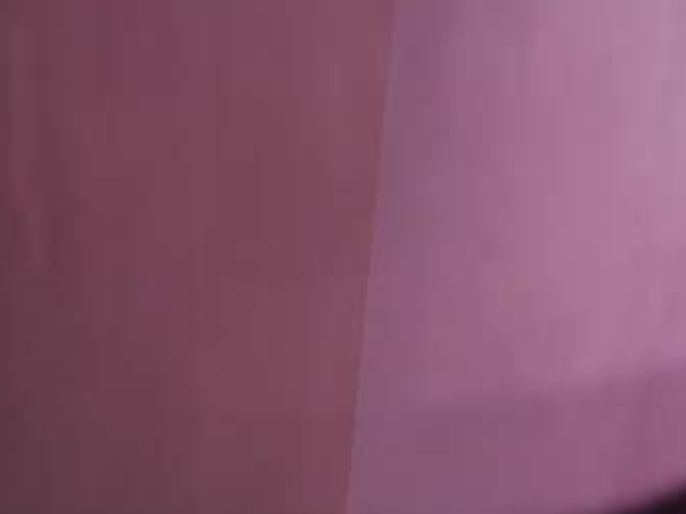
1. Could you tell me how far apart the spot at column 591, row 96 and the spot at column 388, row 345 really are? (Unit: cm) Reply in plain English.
I'd say 0.9 centimeters.
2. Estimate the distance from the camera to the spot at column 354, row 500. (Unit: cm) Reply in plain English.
Close to 3.8 centimeters.
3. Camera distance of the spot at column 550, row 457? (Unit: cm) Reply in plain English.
Looks like 4.0 centimeters.
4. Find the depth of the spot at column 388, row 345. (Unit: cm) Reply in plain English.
About 3.5 centimeters from the camera.
